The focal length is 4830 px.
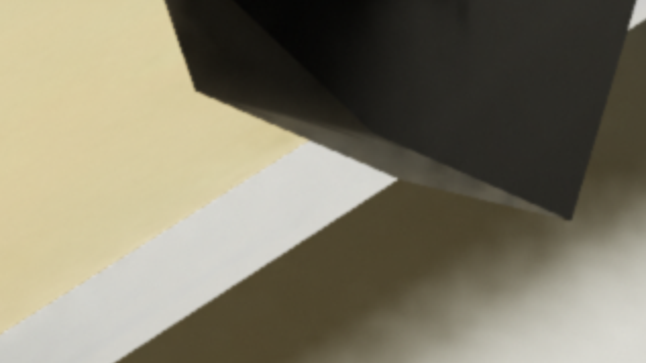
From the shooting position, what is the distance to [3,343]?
3.599 feet

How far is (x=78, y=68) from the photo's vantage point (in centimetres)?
119.4

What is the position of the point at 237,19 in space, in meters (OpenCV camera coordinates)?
(-0.016, -0.031, 0.921)

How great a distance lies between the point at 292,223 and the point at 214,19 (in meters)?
0.248

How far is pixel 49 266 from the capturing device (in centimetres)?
111.8

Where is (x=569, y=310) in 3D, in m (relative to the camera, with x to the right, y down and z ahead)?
(0.068, 0.036, 1.342)

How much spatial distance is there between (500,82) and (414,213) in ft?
1.403

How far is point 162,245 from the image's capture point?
1.132m

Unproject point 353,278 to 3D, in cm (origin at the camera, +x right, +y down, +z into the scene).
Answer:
(0.9, 2.7, 135.9)

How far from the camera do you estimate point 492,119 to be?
0.960 m

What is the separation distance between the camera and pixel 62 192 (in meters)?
1.145

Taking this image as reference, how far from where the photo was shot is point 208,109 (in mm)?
1176

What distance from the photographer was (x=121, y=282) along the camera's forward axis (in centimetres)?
112.4

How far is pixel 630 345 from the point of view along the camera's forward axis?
1.327 metres
